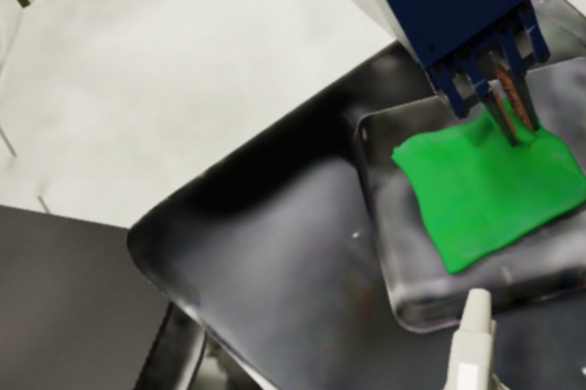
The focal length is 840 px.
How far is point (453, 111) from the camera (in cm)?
53.4
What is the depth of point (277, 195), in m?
0.667
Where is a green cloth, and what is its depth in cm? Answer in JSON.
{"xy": [526, 185], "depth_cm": 58.5}
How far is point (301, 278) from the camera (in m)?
0.620
